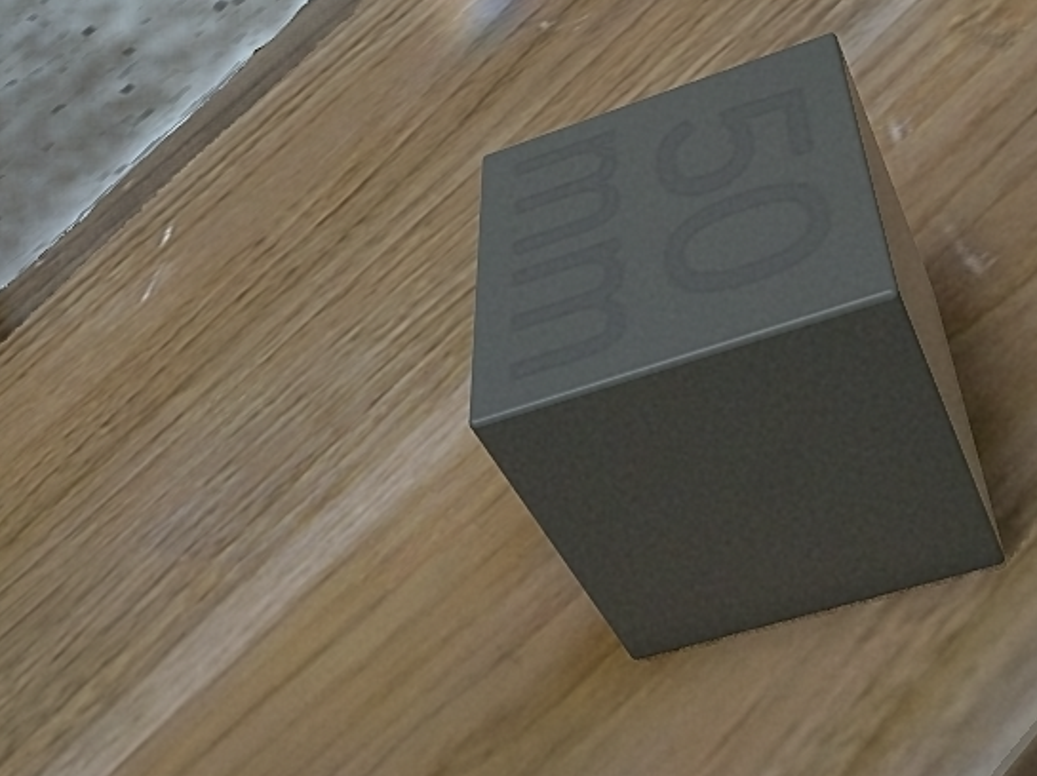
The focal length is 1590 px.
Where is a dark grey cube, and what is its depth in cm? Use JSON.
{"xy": [676, 299], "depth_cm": 18.6}
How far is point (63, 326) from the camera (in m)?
0.338
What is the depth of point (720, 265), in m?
0.187
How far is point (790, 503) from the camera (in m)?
0.195
